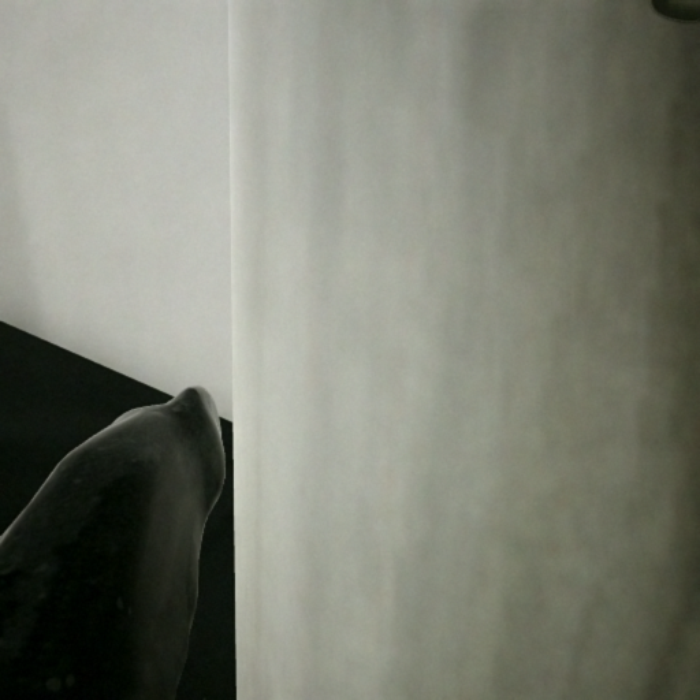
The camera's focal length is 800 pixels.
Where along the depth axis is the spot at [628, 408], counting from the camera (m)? Roughly 0.019 m.
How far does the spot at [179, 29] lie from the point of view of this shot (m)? Roughly 0.401 m.
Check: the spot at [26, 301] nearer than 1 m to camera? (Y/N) Y.
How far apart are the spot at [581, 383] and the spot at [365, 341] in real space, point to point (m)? Roughly 0.006 m.
